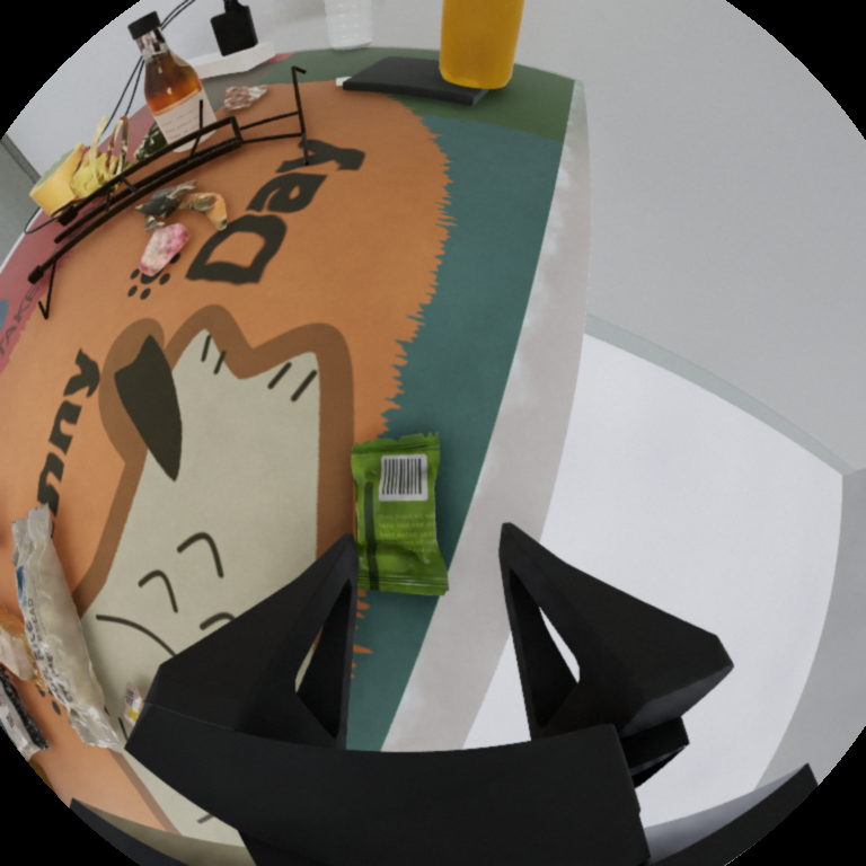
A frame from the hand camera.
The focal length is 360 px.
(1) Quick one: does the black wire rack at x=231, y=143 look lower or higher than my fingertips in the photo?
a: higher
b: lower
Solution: a
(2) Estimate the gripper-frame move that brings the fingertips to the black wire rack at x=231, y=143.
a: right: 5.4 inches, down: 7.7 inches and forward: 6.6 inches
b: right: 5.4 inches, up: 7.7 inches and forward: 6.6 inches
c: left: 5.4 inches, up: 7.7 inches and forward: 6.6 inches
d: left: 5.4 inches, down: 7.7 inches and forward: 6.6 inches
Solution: c
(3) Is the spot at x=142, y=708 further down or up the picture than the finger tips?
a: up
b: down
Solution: b
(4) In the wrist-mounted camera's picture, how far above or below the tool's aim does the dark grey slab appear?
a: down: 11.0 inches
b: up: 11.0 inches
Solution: b
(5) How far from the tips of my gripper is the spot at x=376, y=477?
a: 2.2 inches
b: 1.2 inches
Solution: b
